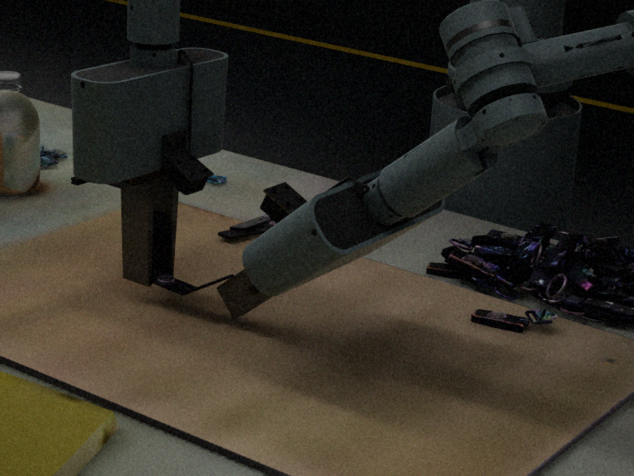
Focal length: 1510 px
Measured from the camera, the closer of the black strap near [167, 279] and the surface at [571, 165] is the black strap near [167, 279].
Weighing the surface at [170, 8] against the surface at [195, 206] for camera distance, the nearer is the surface at [170, 8].
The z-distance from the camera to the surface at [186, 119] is 124 centimeters.
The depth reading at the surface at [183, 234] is 145 centimeters.
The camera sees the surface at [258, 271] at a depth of 111 centimeters.
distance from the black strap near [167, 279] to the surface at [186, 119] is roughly 14 centimeters
